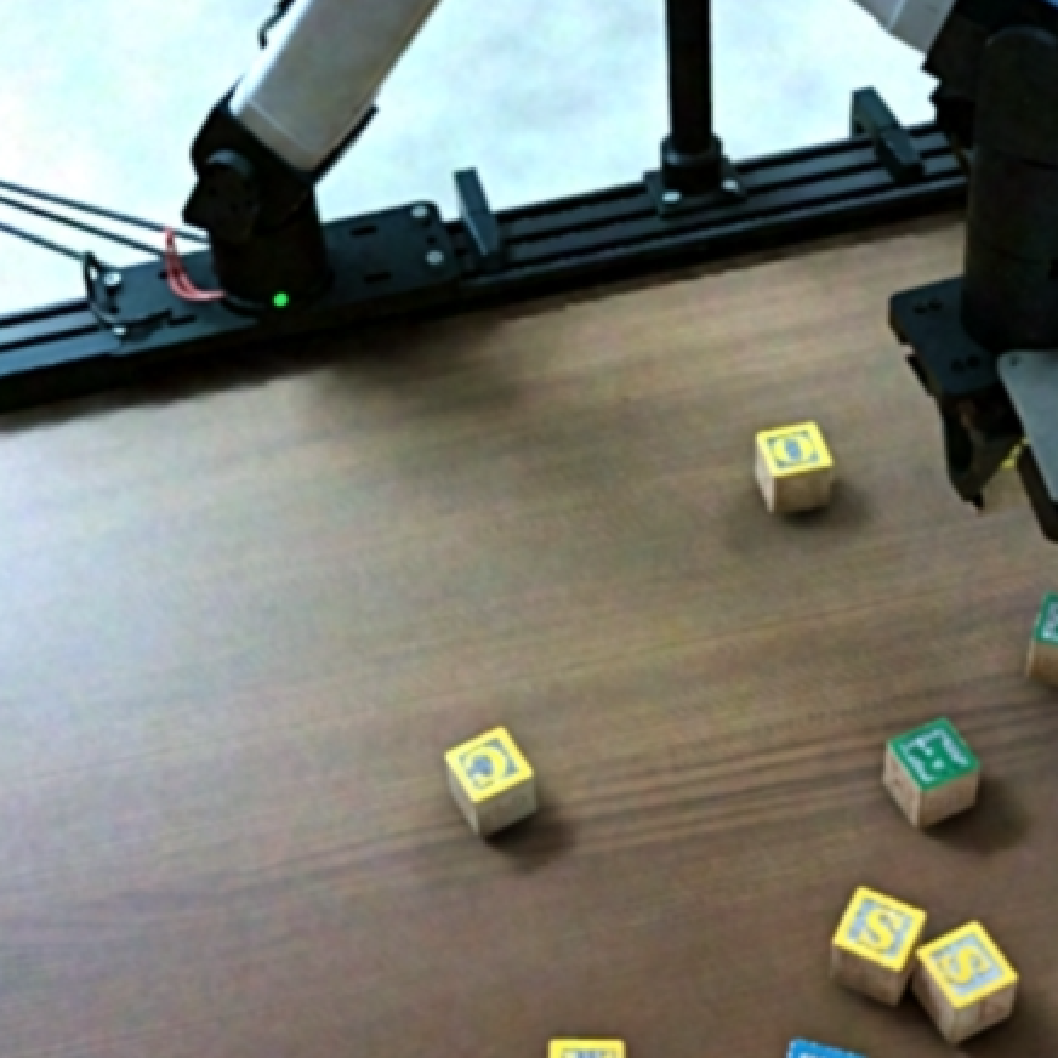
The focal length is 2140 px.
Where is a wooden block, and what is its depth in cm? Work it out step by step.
Position in the image: (785, 464)
Endpoints: (786, 428), (802, 509)
Size in pixels = √((802 − 786)² + (509 − 428)²) = 83 px
Real size ≈ 4.1 cm
Distance = focal length × real size ÷ size in pixels = 2140 × 4.1 ÷ 83 = 105.7 cm
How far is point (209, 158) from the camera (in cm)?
109.0
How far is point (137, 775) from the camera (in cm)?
100.1
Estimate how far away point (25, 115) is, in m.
2.569
